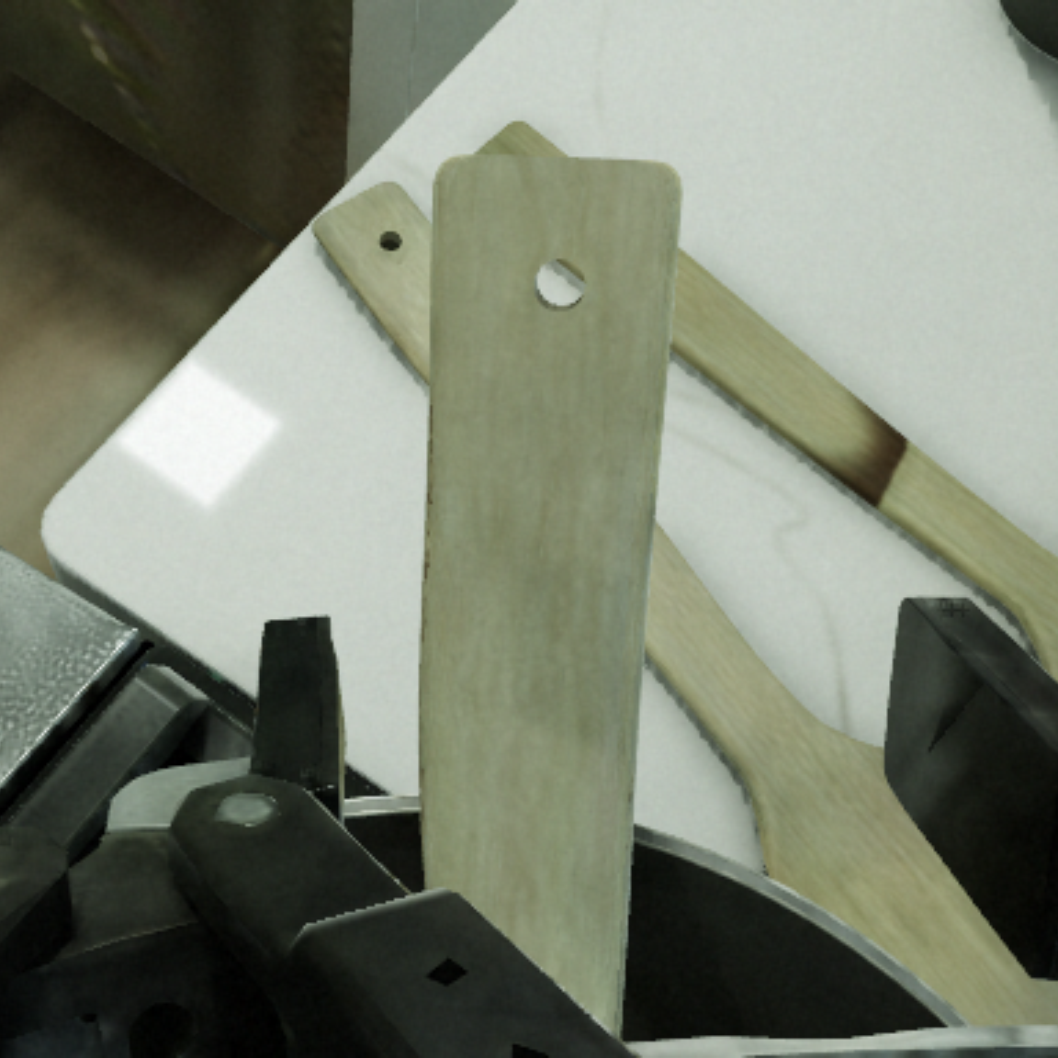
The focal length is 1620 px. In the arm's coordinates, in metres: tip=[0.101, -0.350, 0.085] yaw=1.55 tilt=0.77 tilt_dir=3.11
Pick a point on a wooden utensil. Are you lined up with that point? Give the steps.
Wooden utensil: at (516, 505)
Where the gripper would land if lowered straight down: (555, 775)
Error right in the picture ≈ -0.006 m
Error up in the picture ≈ 0.027 m
Picture right, in the arm's axes = (cos(yaw), sin(yaw)) = (cos(1.55), sin(1.55)) = (0.021, 1.000)
Picture up, in the arm's axes = (-sin(yaw), cos(yaw)) = (-1.000, 0.021)
Move = error right × picture right + error up × picture up = -0.006 × (0.021, 1.000) + 0.027 × (-1.000, 0.021) = (-0.027, -0.005) m
New position = tip + move = (0.101, -0.350) + (-0.027, -0.005) = (0.074, -0.355) m
Length of the move = √((-0.027)² + (-0.005)²) = 0.027 m
Lined up (within 0.02 m)? 0.027 ≥ 0.02, so no
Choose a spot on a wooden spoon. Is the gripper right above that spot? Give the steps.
Wooden spoon: at (750, 348)
Where the gripper would land if lowered straight down: (555, 775)
Error right in the picture ≈ 0.093 m
Error up in the picture ≈ 0.162 m
Picture right, in the arm's axes = (cos(yaw), sin(yaw)) = (cos(1.55), sin(1.55)) = (0.021, 1.000)
Picture up, in the arm's axes = (-sin(yaw), cos(yaw)) = (-1.000, 0.021)
Move = error right × picture right + error up × picture up = 0.093 × (0.021, 1.000) + 0.162 × (-1.000, 0.021) = (-0.160, 0.096) m
New position = tip + move = (0.101, -0.350) + (-0.160, 0.096) = (-0.059, -0.254) m
Length of the move = √((-0.160)² + 0.096²) = 0.187 m
Lined up (within 0.02 m)? 0.187 ≥ 0.02, so no
